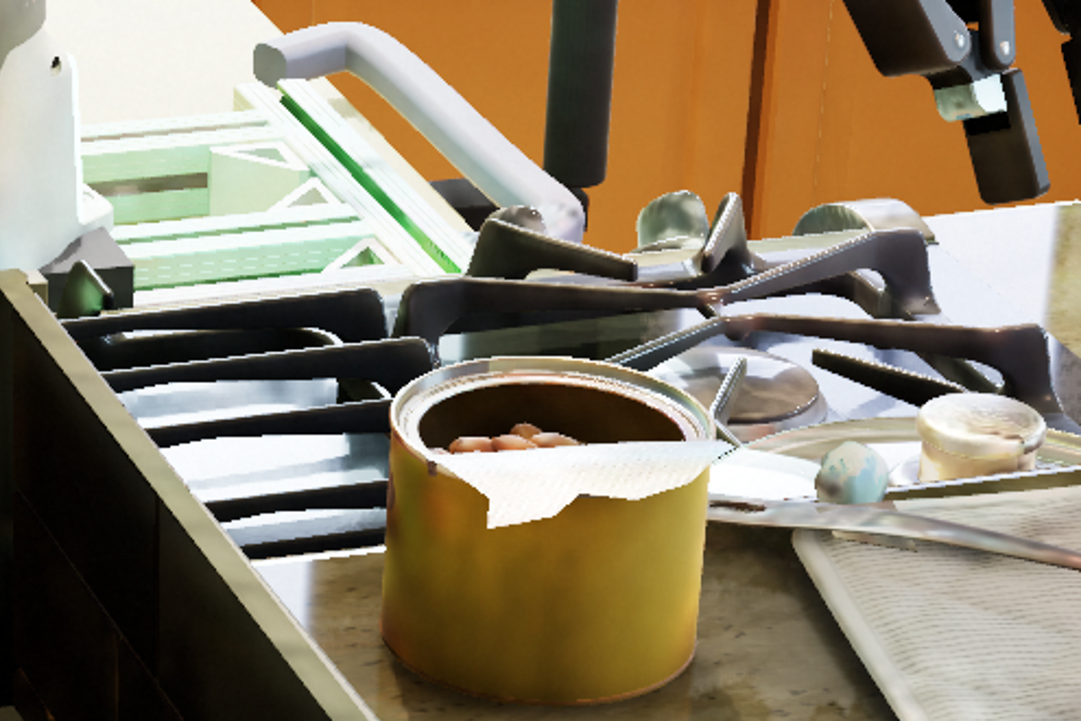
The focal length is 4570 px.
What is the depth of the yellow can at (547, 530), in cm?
117.5
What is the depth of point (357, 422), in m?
1.621
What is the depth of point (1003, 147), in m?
1.323
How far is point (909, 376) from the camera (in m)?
1.662
